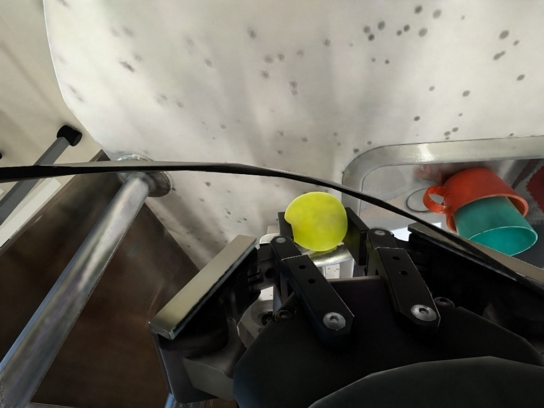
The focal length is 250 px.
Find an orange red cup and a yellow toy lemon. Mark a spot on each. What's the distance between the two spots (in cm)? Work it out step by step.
Orange red cup: pixel (475, 188), depth ≈ 21.8 cm
Yellow toy lemon: pixel (321, 223), depth ≈ 13.9 cm
Difference across the image ≈ 15.0 cm
Depth difference = 21.8 - 13.9 = 7.9 cm
Total distance = √(difference across the image² + depth difference²) = √(15.0² + 7.9²) = 17.0 cm
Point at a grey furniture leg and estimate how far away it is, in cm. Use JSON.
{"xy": [63, 138], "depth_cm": 86.6}
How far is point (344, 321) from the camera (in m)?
0.070
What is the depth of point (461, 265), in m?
0.101
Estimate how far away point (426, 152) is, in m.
0.154
